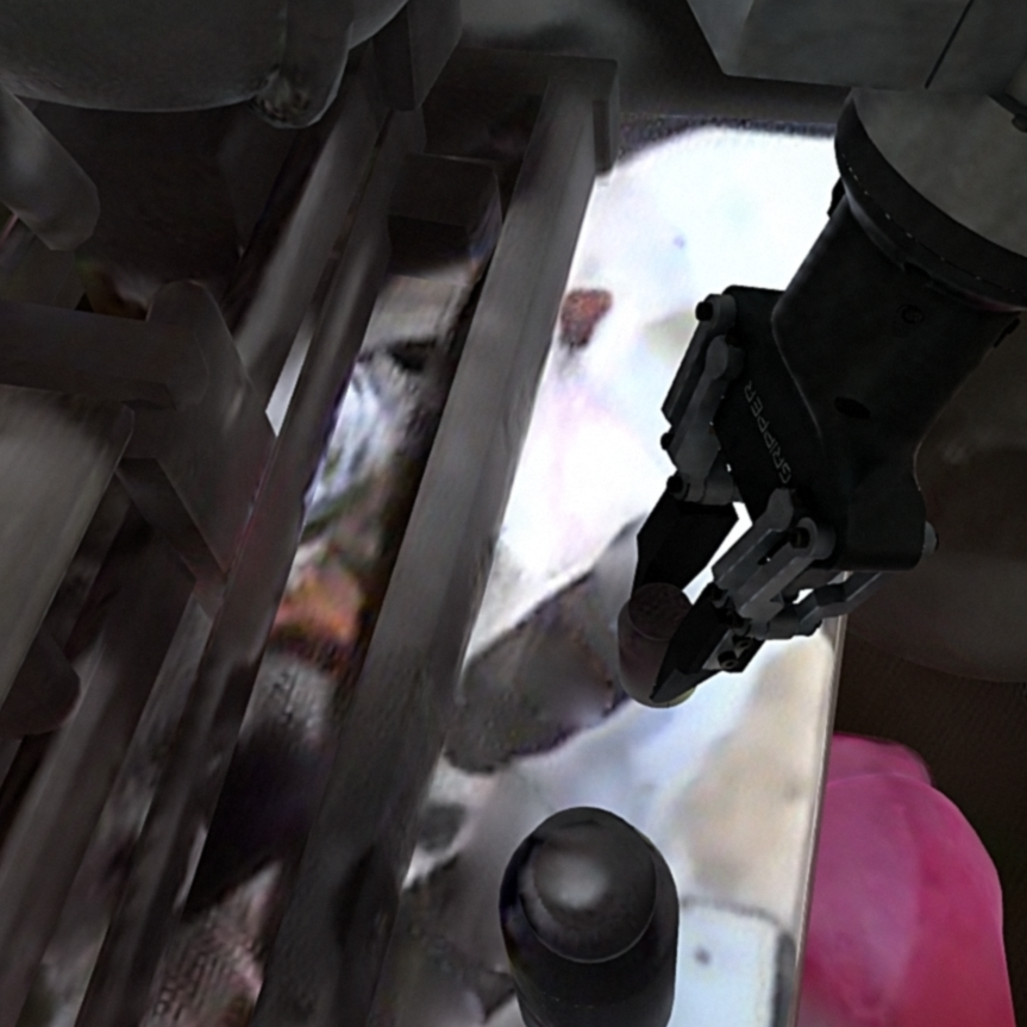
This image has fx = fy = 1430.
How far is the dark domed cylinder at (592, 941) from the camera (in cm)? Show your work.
Real span ≈ 4.4 cm
Endpoints: (504, 941), (678, 941)
Span in pixels = 678 − 504 = 174 px
Depth = focal length × real span / span in pixels = 1430 × 4.4 / 174 = 36.2 cm
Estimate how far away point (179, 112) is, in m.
0.440
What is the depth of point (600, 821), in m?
0.358
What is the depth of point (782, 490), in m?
0.353
